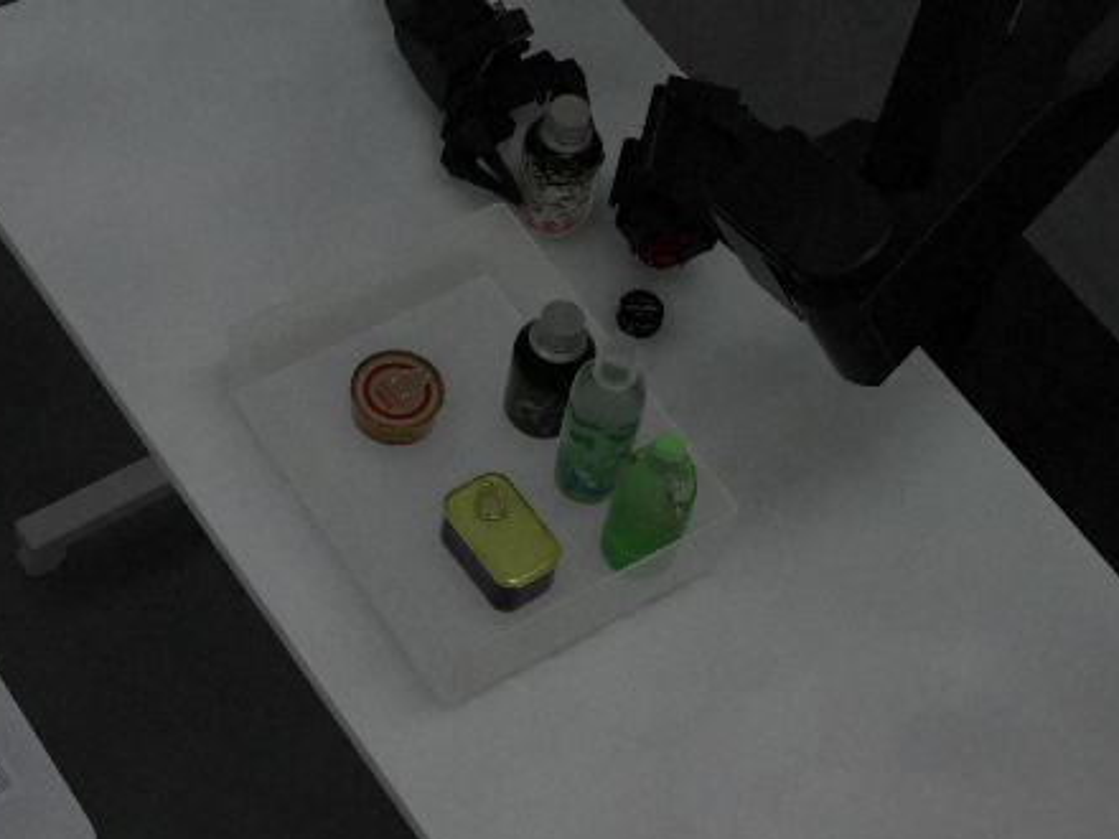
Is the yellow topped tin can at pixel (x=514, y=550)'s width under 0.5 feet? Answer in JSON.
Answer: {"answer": true}
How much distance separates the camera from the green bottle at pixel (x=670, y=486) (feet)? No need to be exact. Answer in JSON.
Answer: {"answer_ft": 7}
